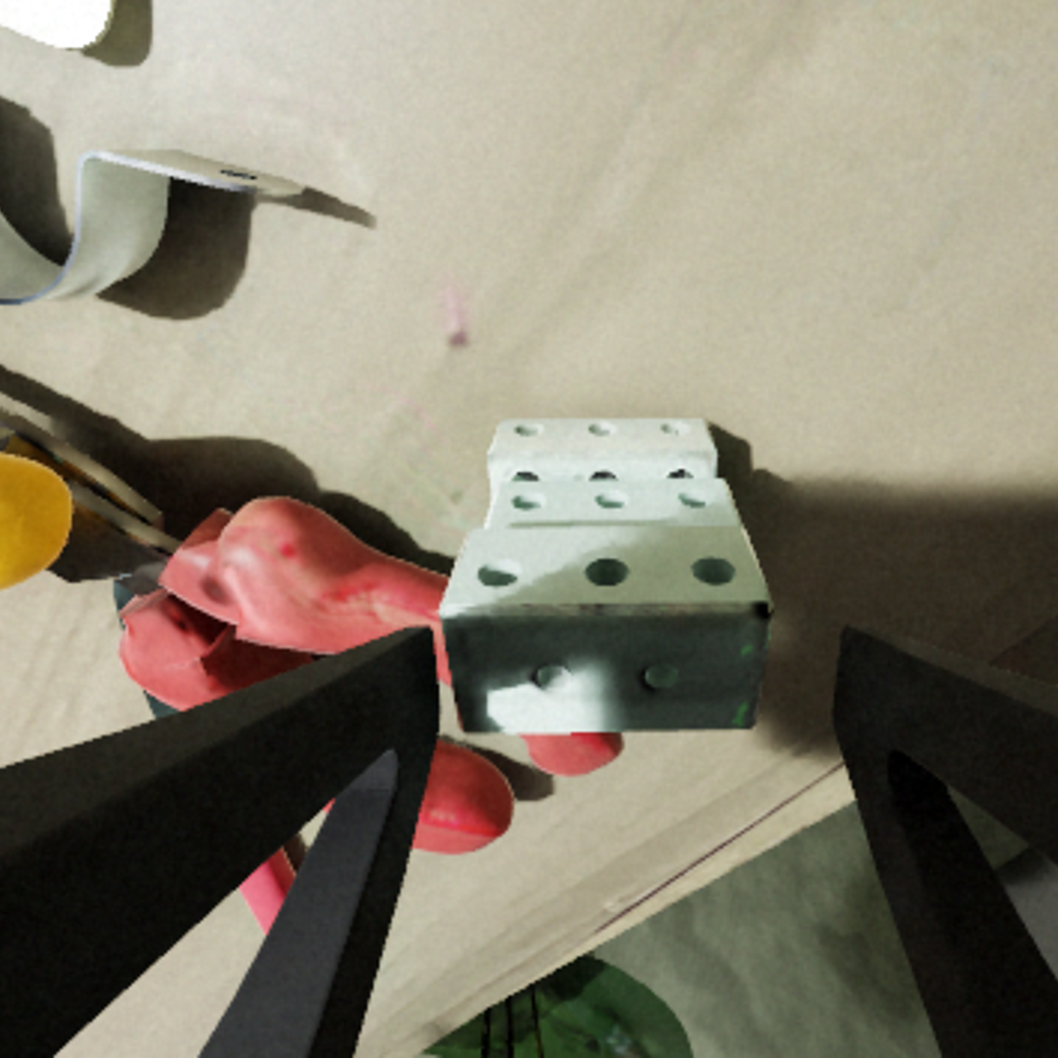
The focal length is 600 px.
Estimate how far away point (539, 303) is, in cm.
10.1
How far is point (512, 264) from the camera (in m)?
0.098
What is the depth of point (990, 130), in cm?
9.0
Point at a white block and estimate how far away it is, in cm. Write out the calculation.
Position in the image: (545, 620)
Opposite edges: (442, 631), (770, 627)
Apparent span = √((770 − 442)² + (631 − 627)²) = 328 px
Physical span ≈ 3.7 cm
Depth = focal length × physical span / apparent span = 600 × 3.7 / 328 = 6.8 cm
